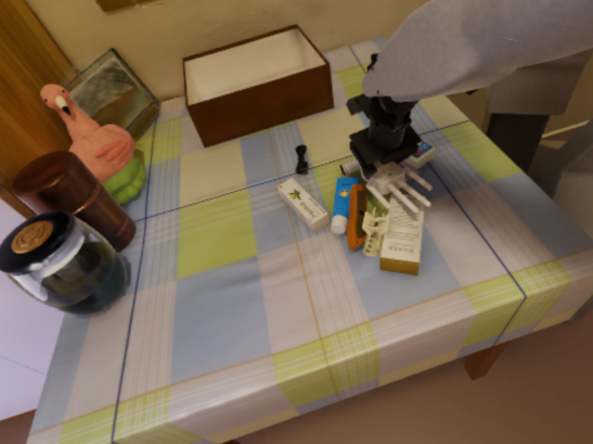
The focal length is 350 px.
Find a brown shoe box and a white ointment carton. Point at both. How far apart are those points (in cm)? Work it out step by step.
Brown shoe box: at (258, 73), depth ≈ 103.3 cm
White ointment carton: at (300, 206), depth ≈ 65.7 cm
Gap across the image ≈ 41.0 cm
Depth gap = 103.3 - 65.7 = 37.6 cm
Distance = sqrt(gap across the image^2 + depth gap^2) = sqrt(41.0^2 + 37.6^2) = 55.6 cm
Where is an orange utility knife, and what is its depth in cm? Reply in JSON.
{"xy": [355, 212], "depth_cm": 62.0}
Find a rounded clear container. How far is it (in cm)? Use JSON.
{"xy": [89, 271], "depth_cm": 53.9}
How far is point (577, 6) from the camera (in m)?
0.235
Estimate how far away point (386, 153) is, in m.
0.573
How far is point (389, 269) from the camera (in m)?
0.563
